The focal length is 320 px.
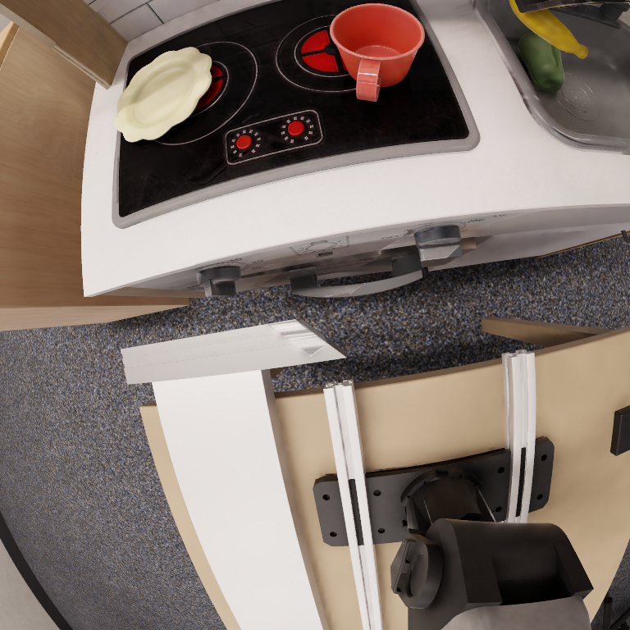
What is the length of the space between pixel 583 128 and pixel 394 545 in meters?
0.441

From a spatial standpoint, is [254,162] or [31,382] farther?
[31,382]

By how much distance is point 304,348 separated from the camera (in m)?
0.221

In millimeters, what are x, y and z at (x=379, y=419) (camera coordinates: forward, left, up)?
(234, -49, -79)

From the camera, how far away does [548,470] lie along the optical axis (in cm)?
19.7

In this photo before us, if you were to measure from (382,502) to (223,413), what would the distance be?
142 mm

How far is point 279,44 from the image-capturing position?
0.627 ft

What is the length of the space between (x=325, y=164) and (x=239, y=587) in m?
0.382

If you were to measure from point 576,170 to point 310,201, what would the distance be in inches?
7.75

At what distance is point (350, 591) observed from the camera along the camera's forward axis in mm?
243

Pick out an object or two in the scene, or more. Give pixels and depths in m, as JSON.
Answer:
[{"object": "red cup", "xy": [361, 34], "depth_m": 0.168}, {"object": "green bell pepper", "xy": [545, 55], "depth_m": 0.174}, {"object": "oven door", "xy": [408, 256], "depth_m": 0.273}, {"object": "oven knob", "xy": [216, 282], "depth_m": 0.234}, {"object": "yellow banana", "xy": [533, 20], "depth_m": 0.105}, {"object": "pale yellow plate", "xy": [142, 114], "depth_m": 0.209}]

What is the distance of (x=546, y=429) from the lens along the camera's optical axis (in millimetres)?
212

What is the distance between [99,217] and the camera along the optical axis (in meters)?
0.224

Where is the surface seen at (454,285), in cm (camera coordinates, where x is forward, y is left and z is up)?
(68.3, -31.2, 6.7)

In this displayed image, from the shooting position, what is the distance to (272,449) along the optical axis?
0.747ft

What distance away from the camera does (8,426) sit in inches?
38.59

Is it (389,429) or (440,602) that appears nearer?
(440,602)
